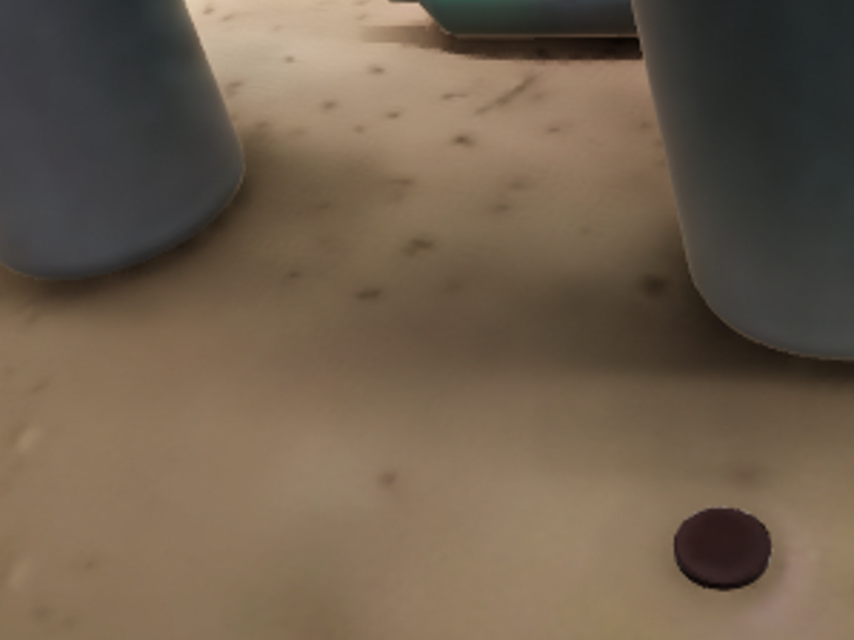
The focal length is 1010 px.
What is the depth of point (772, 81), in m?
0.122
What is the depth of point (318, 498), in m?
0.157
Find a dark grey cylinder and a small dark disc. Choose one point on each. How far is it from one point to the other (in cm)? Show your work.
Dark grey cylinder: at (115, 121), depth: about 18.9 cm
Small dark disc: at (712, 558), depth: about 13.4 cm
Offset in the image plane: about 12.5 cm
Depth offset = 18.9 - 13.4 = 5.5 cm
Total distance = sqrt(offset in the image plane^2 + depth offset^2) = sqrt(12.5^2 + 5.5^2) = 13.7 cm
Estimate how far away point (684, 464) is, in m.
0.149
